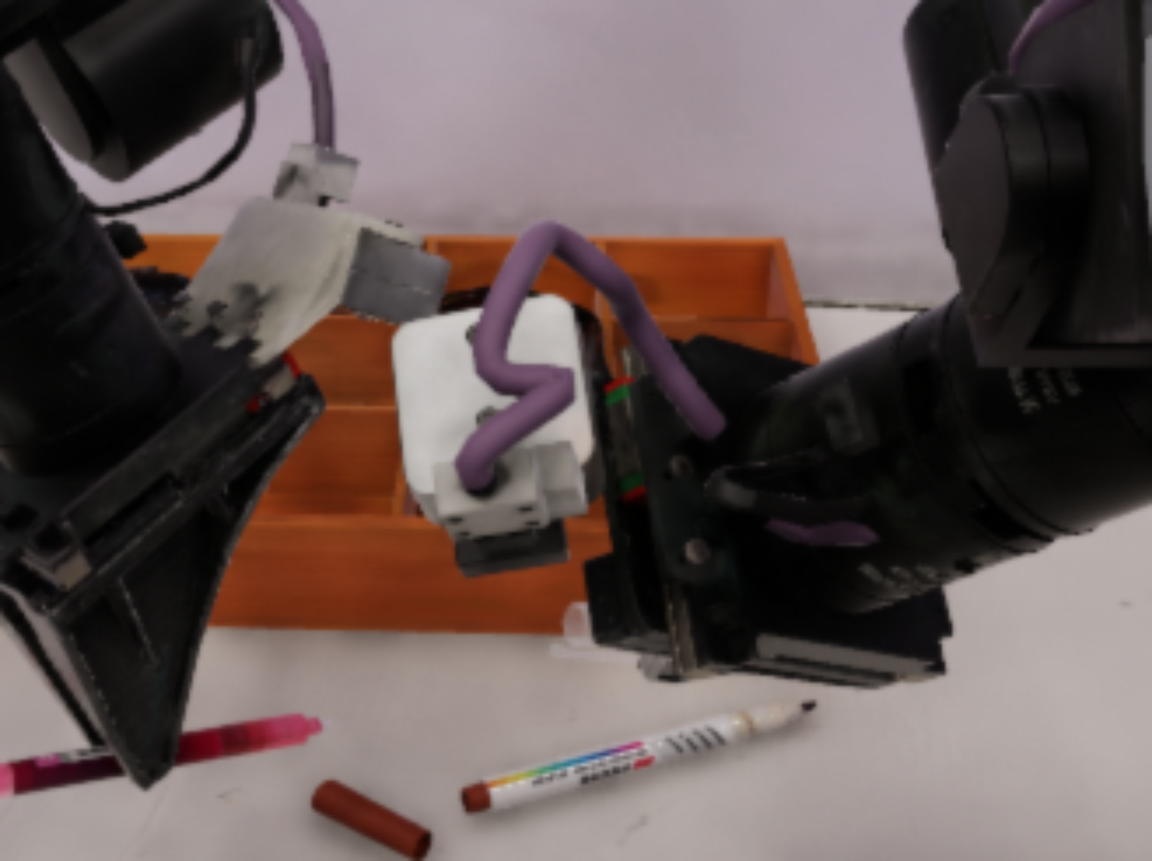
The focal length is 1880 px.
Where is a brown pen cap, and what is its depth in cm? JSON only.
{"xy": [400, 838], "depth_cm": 60.9}
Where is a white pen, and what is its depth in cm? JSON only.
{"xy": [505, 789], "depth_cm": 62.8}
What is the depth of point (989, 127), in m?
0.326
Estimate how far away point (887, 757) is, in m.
0.652
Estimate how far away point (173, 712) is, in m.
0.546
